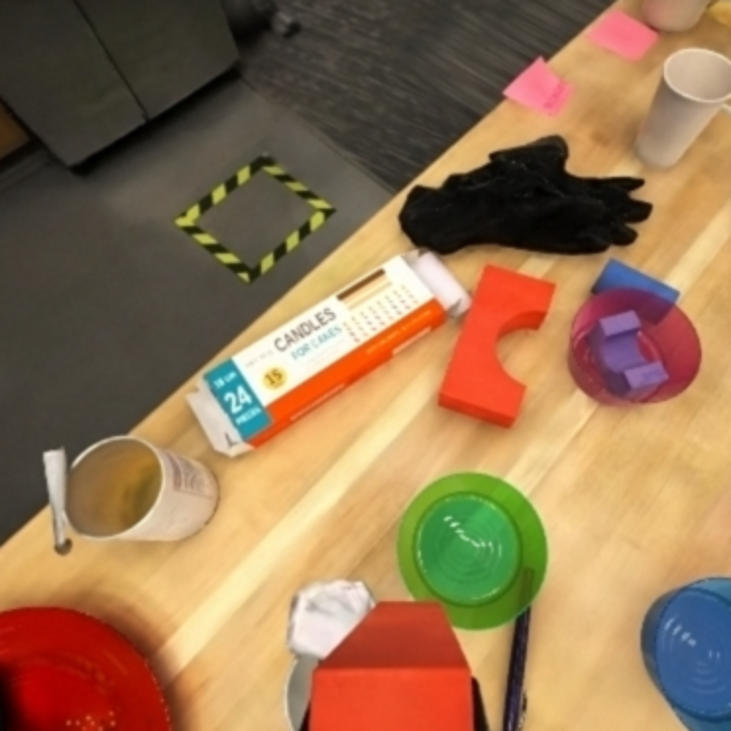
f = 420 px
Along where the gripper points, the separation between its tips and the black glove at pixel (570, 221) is 33.9 centimetres.
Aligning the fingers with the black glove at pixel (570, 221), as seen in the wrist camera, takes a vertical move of 24.2 centimetres up.
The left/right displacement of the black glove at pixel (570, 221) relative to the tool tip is 16.0 centimetres right.
